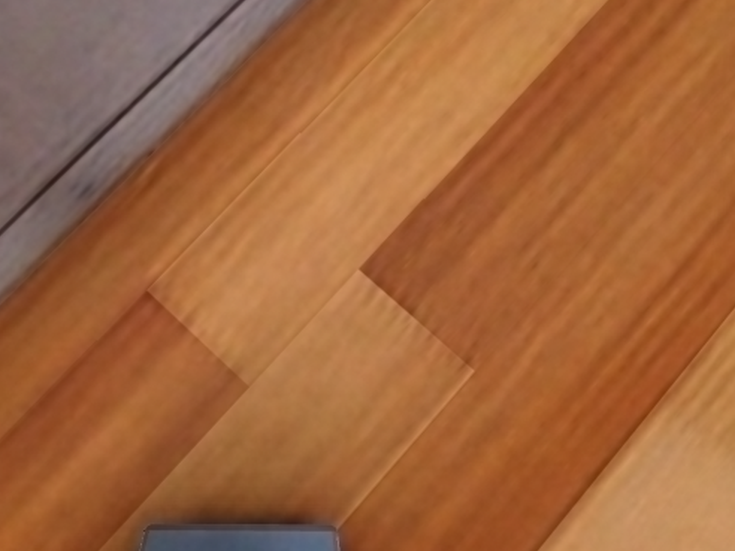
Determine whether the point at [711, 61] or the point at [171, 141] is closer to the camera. point at [171, 141]
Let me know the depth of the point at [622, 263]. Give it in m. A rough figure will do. 0.11
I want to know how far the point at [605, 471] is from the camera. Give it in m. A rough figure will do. 0.10
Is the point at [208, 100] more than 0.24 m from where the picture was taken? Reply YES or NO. NO.
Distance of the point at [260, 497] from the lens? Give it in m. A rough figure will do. 0.08
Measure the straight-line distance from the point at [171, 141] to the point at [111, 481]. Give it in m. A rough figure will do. 0.07
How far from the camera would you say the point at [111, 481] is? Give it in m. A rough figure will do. 0.08
